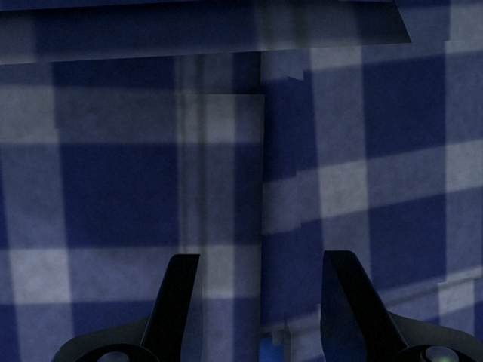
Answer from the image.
Question: Is the gripper's aim off the spot at <235, 204> by no more than 4 centimeters?
Answer: yep

Question: How far ahead, along the approach direction, is the spot at <235, 204> from the gripper fingers? In cm, please.
Answer: Estimated 2 centimeters.

Question: In a straight line, how far is the spot at <478, 32> from the fingertips? In cm, please.
Answer: It's 10 centimeters.

Question: to reach the spot at <308, 141> the gripper should move how much each direction in its frame
In cm, please.
Answer: 1 centimeter to the right, 3 centimeters up and 3 centimeters forward from the fingertips.

